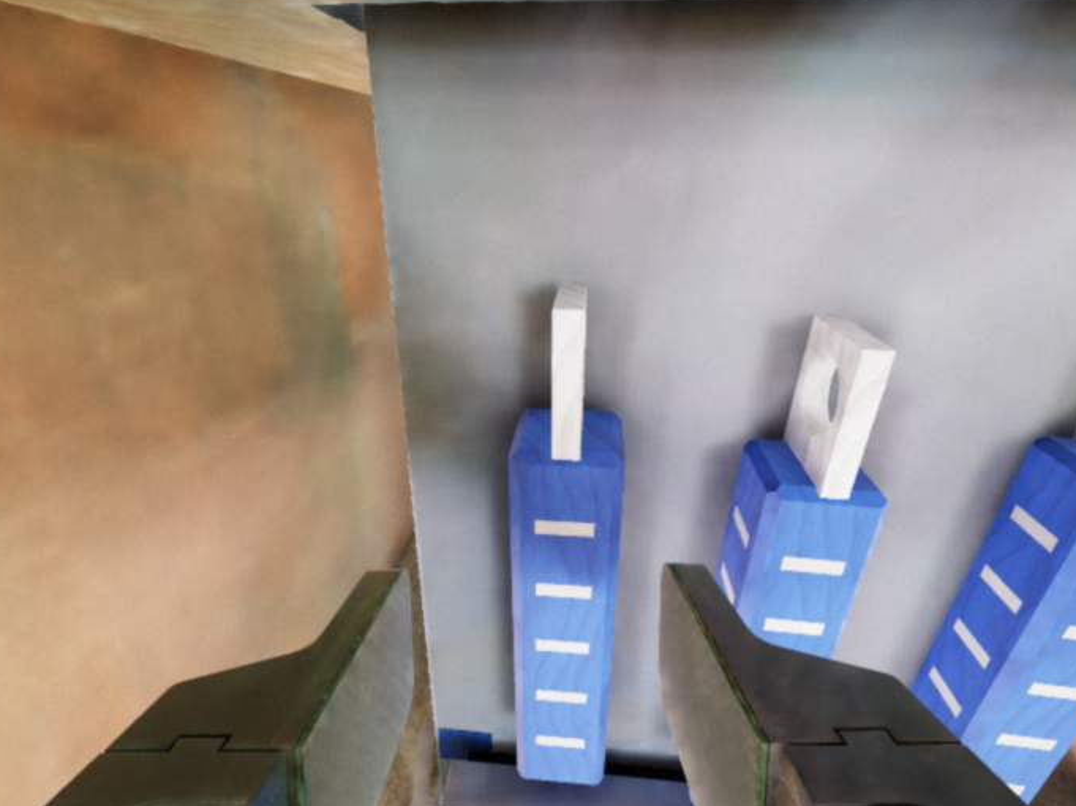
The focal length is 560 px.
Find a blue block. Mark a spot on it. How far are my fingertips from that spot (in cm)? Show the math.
Where the fingertips would meet: pixel (535, 626), depth ~ 8.4 cm
Blue block: pixel (568, 670), depth ~ 11.9 cm
Forward = object depth - fingertip depth = 11.9 - 8.4 = 3.5 cm
Right of the fingertips ~ 0.7 cm
Down from the fingertips ~ 2.3 cm
Total distance = sqrt(forward**2 + right**2 + down**2) = sqrt(3.5**2 + 0.7**2 + 2.3**2) = 4.2 cm
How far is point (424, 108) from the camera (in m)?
0.096
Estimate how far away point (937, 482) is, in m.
0.116
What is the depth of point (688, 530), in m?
0.126
